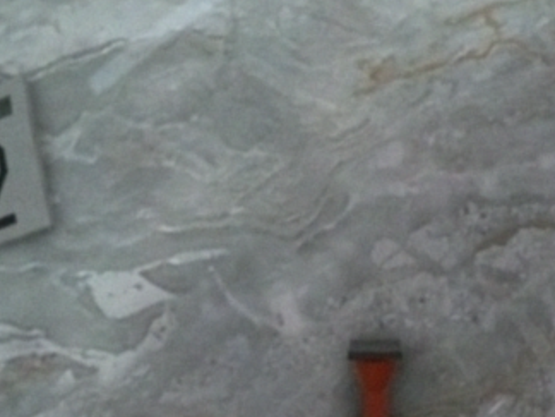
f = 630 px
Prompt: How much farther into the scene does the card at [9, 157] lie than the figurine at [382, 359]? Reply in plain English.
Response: Behind the figurine at [382, 359], at a greater camera distance, sits the card at [9, 157], by 3.9 cm.

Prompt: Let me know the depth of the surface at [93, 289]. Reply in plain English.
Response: The estimated depth of the surface at [93, 289] from the camera is 26.1 cm.

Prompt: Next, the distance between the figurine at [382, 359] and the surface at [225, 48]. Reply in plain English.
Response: The distance separating the figurine at [382, 359] and the surface at [225, 48] is roughly 13.7 cm.

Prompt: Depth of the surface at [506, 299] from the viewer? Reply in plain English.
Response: The surface at [506, 299] appears at a camera distance of 23.5 cm.

